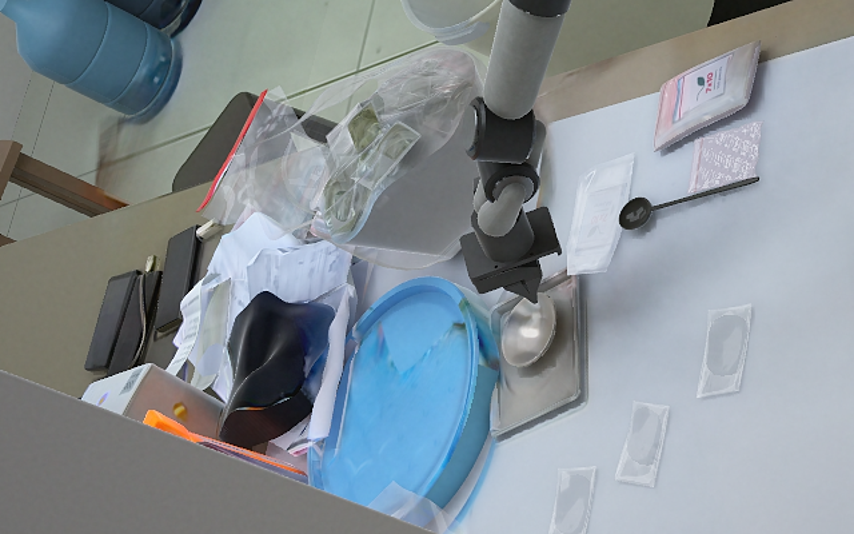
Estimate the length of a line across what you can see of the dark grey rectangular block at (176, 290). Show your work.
True size ≈ 16.5 cm
Edge pixels: (170, 329), (187, 228)
Size in the image = √((187 − 170)² + (329 − 228)²) = 102 px
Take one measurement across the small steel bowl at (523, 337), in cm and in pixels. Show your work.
True size ≈ 8.9 cm
Edge pixels: (512, 365), (547, 295)
Size in the image = √((547 − 512)² + (365 − 295)²) = 78 px
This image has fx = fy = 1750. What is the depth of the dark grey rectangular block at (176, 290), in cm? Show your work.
Depth = focal length × true size ÷ size in the image = 1750 × 16.5 ÷ 102 = 283.1 cm
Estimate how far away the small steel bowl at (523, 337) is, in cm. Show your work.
Depth = focal length × true size ÷ size in the image = 1750 × 8.9 ÷ 78 = 199.7 cm
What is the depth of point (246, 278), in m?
2.503
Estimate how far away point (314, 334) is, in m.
2.270
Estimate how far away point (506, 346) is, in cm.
201.7
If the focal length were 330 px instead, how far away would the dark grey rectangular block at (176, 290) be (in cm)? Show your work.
Depth = focal length × true size ÷ size in the image = 330 × 16.5 ÷ 102 = 53.4 cm
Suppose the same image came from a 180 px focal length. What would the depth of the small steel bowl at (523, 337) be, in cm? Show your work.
Depth = focal length × true size ÷ size in the image = 180 × 8.9 ÷ 78 = 20.5 cm
